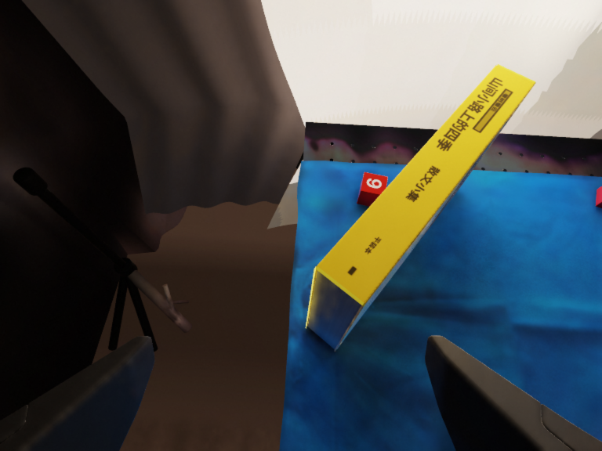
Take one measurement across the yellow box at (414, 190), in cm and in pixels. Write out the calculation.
Actual size: about 30.0 cm
Edge pixels: (310, 328), (508, 69)
Size in pixels = sqrt((508 - 310)^2 + (328 - 69)^2) = 326 px
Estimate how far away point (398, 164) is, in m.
0.48
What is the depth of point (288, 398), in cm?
33.7
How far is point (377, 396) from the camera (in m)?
0.34
